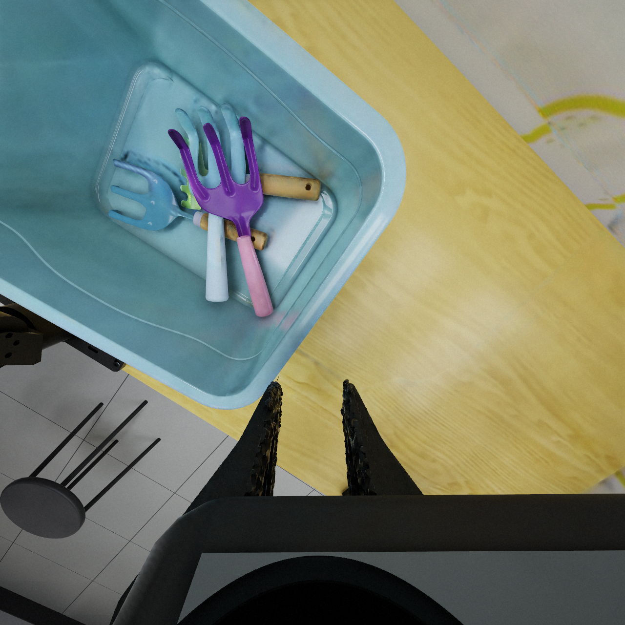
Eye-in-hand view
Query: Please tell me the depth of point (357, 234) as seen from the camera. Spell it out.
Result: six inches
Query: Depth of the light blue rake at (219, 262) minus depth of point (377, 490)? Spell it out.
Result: nine inches
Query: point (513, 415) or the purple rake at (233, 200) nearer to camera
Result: the purple rake at (233, 200)
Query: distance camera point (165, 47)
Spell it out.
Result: nine inches
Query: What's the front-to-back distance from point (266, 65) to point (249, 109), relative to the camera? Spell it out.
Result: three inches
